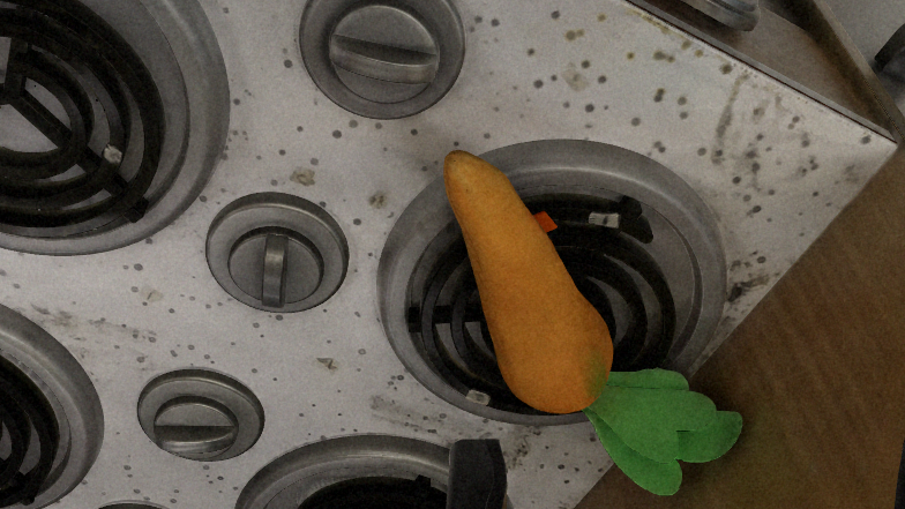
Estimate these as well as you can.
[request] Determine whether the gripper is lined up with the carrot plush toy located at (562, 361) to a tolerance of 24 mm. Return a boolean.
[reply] false
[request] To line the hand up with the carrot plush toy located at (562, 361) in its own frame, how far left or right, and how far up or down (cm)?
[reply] left 0.7 cm, down 4.7 cm
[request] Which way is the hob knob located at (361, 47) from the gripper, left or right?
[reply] left
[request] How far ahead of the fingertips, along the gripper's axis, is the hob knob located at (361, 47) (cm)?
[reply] ~17.6 cm
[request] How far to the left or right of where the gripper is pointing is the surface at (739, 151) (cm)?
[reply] right 5.6 cm
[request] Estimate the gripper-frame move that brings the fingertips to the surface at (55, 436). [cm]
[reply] left 21.5 cm, down 10.5 cm, forward 24.1 cm
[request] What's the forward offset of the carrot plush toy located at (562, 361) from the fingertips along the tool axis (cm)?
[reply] ~17.7 cm
